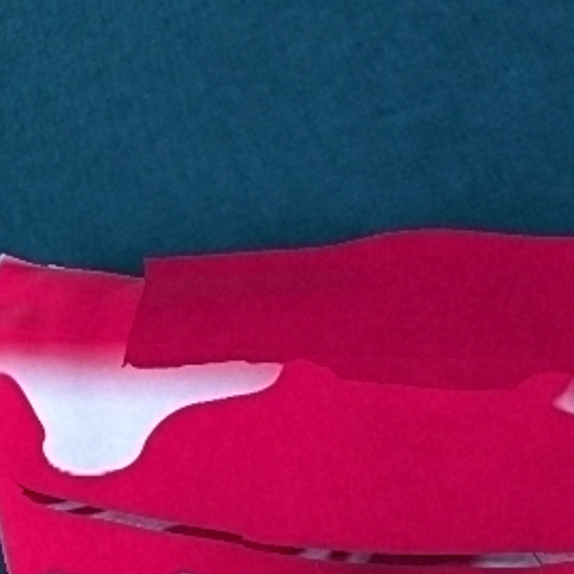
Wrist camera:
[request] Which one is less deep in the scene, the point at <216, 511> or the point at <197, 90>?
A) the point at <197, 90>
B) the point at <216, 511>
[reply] B) the point at <216, 511>
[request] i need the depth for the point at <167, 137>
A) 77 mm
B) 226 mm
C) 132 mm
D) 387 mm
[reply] B) 226 mm
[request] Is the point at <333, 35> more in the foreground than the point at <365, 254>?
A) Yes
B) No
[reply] B) No
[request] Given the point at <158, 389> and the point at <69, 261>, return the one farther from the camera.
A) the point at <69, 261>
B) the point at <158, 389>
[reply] A) the point at <69, 261>
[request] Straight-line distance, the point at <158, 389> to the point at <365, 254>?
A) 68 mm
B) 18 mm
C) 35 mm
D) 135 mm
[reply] A) 68 mm
